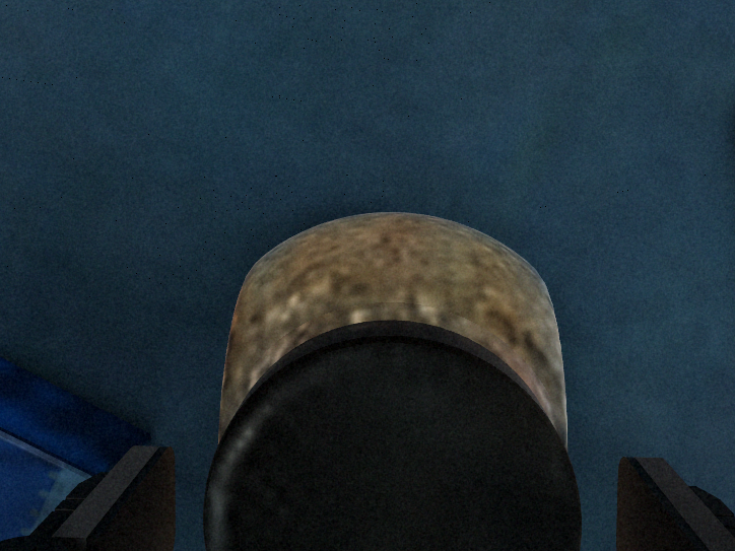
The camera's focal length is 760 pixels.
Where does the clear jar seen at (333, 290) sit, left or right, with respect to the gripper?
The answer is left.
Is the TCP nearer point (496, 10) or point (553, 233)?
Point (553, 233) is closer.
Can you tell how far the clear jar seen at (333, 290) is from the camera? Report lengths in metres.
The camera is 0.151 meters from the clear jar seen at (333, 290).
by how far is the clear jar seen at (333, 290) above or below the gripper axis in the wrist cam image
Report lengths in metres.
Approximately 0.038 meters up.
